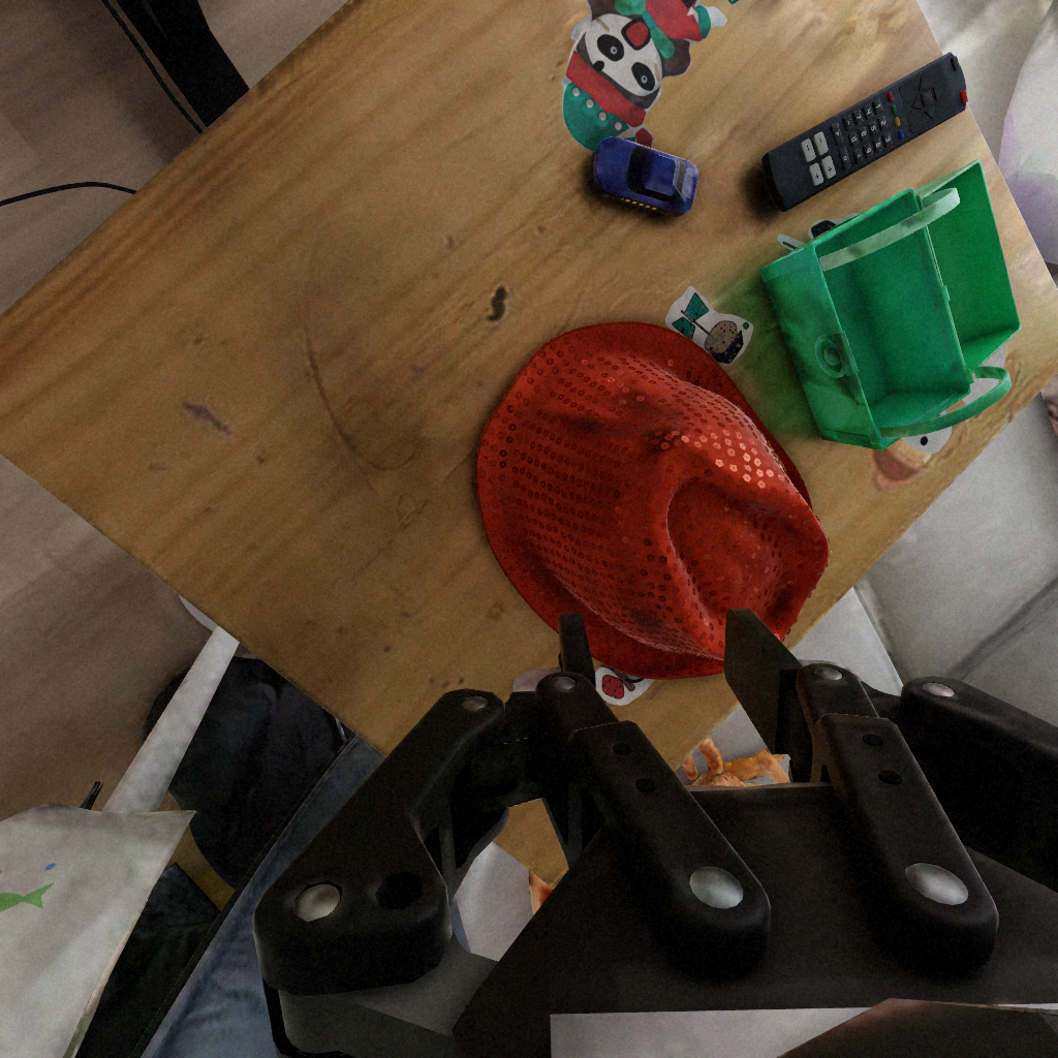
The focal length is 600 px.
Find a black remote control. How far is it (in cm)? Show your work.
Pixel: (787, 188)
Opposite edges: (851, 105), (881, 158)
Span in the image = √((881 - 851)² + (158 - 105)²) = 61 px
True span ≈ 3.8 cm
Depth = focal length × true span / span in the image = 600 × 3.8 / 61 = 37.4 cm
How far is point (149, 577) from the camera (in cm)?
121.3
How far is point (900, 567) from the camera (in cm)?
114.7
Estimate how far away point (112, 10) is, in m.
0.541
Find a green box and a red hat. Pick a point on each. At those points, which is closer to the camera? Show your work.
Green box: pixel (865, 311), depth ≈ 43.0 cm
Red hat: pixel (714, 507), depth ≈ 32.2 cm
Depths: 32.2 < 43.0
Closer: red hat
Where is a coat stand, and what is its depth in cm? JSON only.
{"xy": [151, 761], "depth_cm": 54.2}
